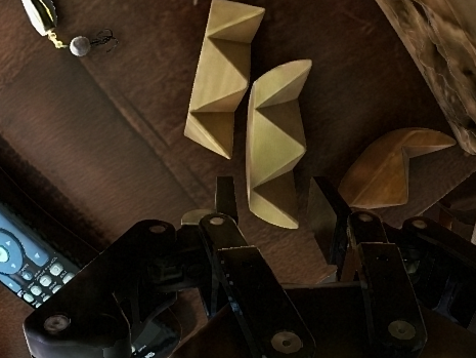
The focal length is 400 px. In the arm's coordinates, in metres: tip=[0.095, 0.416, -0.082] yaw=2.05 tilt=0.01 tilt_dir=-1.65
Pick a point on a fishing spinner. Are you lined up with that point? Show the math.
Fishing spinner: pixel (39, 7)
Spot straight below the gripper: (269, 193)
Error right in the image: about -0.104 m
Error up in the image: about 0.080 m
Image right, in the arm's axes = (cos(yaw), sin(yaw)) = (cos(2.05), sin(2.05)) = (-0.461, 0.887)
Image up, in the arm's axes = (-sin(yaw), cos(yaw)) = (-0.887, -0.461)
Move = error right * image right + error up * image up = -0.104 * (-0.461, 0.887) + 0.080 * (-0.887, -0.461) = (-0.023, -0.129) m
New position = tip + move = (0.095, 0.416) + (-0.023, -0.129) = (0.072, 0.287) m
Distance to move = sqrt((-0.023)^2 + (-0.129)^2) = 0.131 m
Lined up (within 0.02 m)? 0.131 >= 0.02, so no
